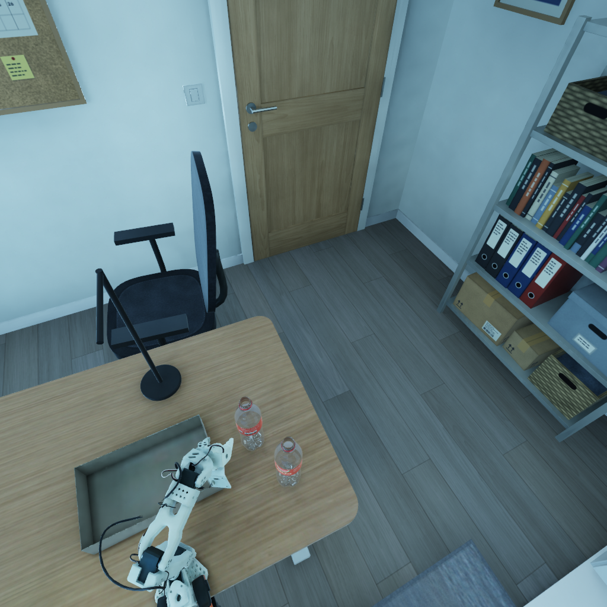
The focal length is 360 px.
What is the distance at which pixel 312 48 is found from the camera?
1742mm

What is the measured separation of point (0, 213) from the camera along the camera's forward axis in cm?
166.5

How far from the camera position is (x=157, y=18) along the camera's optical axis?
4.691 feet

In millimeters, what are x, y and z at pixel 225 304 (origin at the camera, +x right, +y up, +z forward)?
(-496, -9, 2283)

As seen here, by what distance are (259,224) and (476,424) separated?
1.70 metres

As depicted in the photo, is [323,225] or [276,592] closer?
[276,592]

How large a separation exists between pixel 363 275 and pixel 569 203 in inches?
49.60

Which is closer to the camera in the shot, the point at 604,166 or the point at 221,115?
the point at 604,166

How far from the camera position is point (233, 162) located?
1.96 meters

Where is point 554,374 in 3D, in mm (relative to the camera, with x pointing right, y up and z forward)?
(1199, -341, 1715)

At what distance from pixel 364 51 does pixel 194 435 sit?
1.99m

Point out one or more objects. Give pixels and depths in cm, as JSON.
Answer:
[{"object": "clear bottle", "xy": [252, 438], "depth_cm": 90.2}]

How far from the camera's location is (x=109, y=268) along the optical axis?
2116 millimetres

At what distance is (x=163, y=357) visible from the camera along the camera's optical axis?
116.5 centimetres

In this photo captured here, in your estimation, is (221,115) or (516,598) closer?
(516,598)

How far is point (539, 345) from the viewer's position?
1822mm

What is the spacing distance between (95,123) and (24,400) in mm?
1205

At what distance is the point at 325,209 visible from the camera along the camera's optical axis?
2518mm
